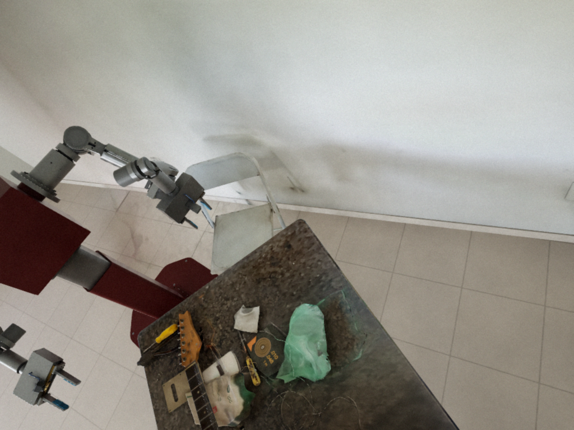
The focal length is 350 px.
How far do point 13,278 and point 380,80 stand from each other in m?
1.332

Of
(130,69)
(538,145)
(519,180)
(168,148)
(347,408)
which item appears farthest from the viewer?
(168,148)

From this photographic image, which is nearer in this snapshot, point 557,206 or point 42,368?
point 42,368

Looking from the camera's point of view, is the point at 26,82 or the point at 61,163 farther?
the point at 26,82

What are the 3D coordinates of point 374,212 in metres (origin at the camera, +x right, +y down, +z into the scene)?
(0.491, -0.014, 1.940)

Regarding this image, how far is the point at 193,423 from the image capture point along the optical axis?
3.344 feet

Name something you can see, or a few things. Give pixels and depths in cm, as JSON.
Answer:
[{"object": "beige cover plate", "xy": [184, 384], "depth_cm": 108.7}, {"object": "guitar", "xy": [188, 341], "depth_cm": 111.3}, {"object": "green plastic bag", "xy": [301, 322], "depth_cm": 99.7}, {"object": "folding chair", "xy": [231, 238], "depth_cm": 175.9}]

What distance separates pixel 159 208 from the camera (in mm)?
1083

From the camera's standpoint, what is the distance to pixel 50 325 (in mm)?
2507

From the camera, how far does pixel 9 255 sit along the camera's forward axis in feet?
3.460

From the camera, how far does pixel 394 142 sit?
54.51 inches

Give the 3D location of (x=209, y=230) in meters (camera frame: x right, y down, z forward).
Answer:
(-0.536, 0.107, 2.410)

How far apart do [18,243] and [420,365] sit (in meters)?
1.613

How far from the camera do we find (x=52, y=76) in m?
1.778

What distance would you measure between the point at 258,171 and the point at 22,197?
35.13 inches

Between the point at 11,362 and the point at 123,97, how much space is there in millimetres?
1233

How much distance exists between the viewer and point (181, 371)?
3.661 feet

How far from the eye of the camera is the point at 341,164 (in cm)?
163.6
